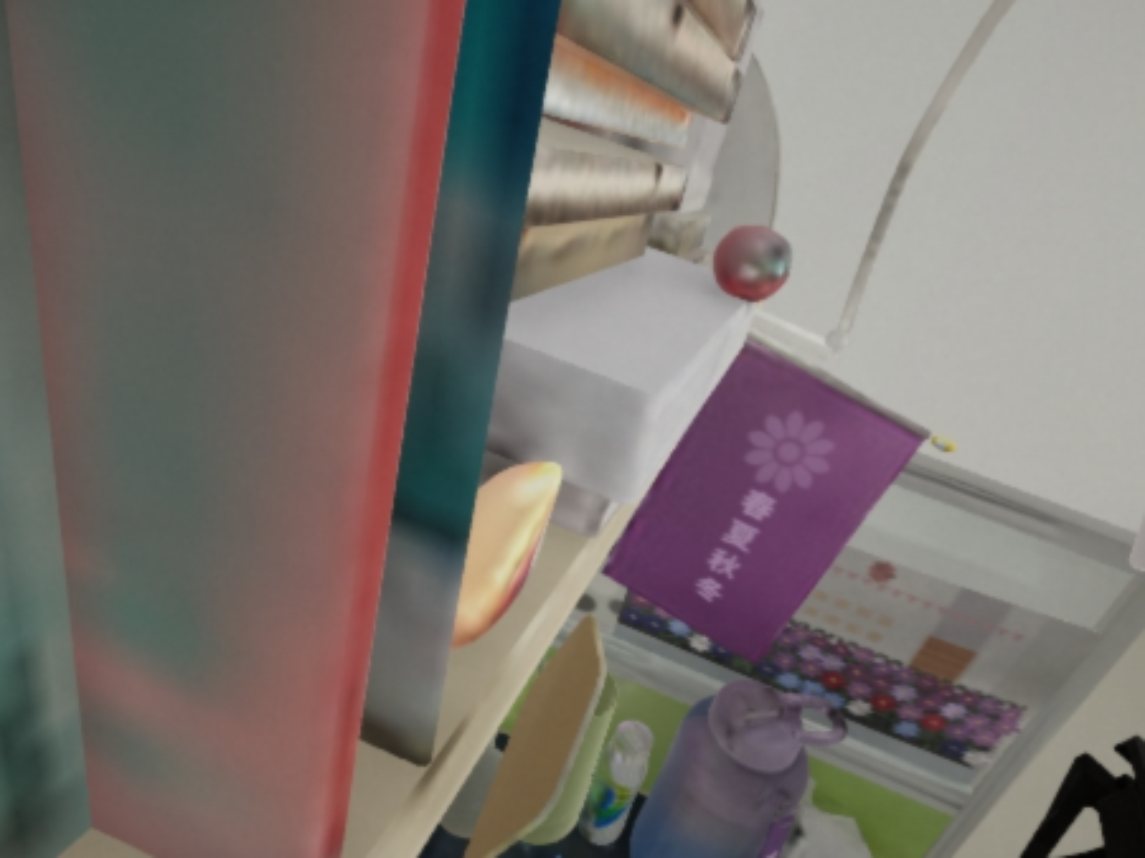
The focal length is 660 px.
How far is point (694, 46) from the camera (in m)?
0.168
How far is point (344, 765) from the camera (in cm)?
7.2
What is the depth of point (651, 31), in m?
0.139
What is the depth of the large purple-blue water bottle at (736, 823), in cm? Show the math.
Real span ≈ 12.5 cm
Opposite edges: (652, 785), (784, 845)
Span in pixels = sqrt((784 - 652)^2 + (845 - 785)^2) = 145 px
Depth = focal length * real span / span in pixels = 660 * 12.5 / 145 = 56.9 cm
